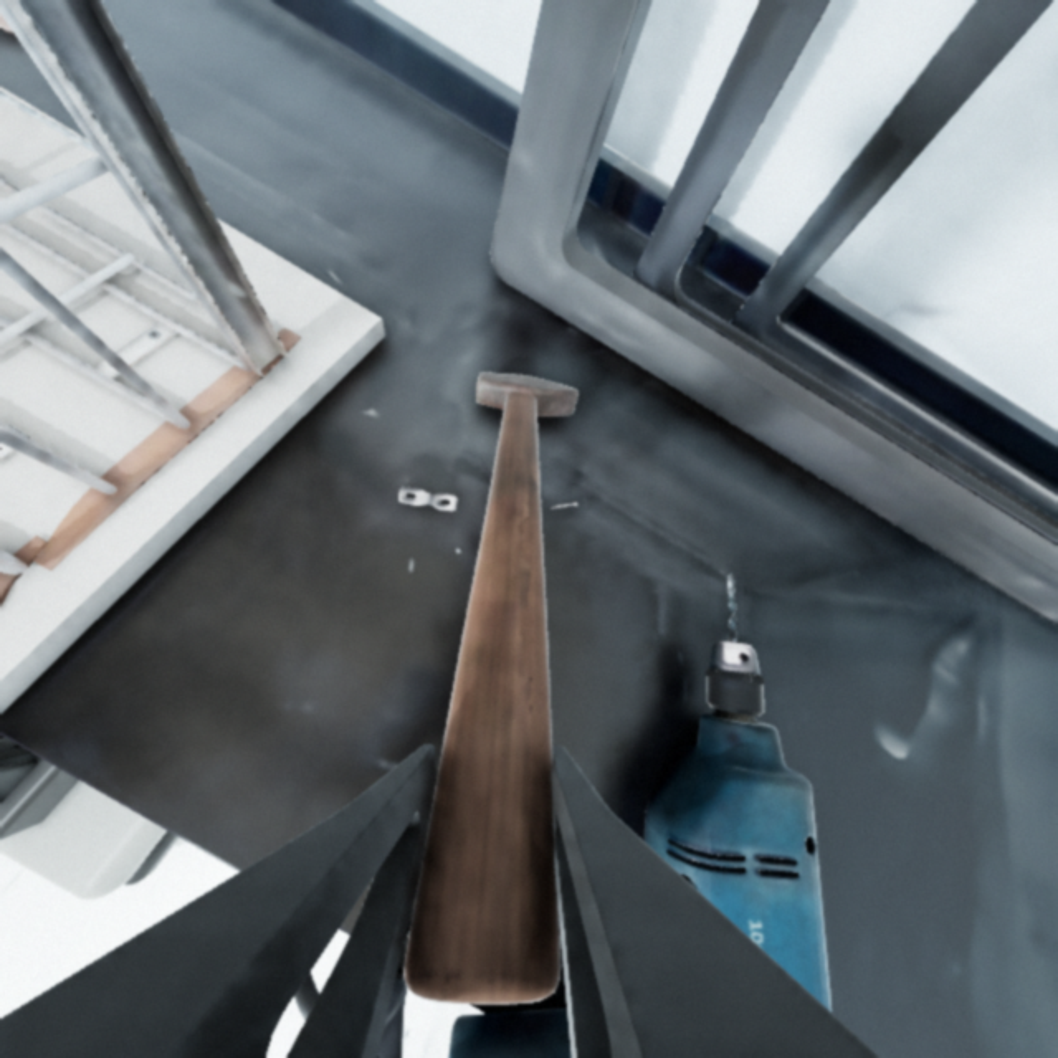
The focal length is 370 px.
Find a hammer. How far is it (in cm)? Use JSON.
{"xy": [465, 938], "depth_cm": 7.3}
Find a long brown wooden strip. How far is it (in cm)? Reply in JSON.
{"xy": [238, 381], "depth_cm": 23.6}
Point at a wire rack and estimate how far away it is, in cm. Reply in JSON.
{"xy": [101, 262], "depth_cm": 24.3}
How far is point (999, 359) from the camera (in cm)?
36.0
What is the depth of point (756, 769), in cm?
19.2
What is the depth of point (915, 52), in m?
0.255
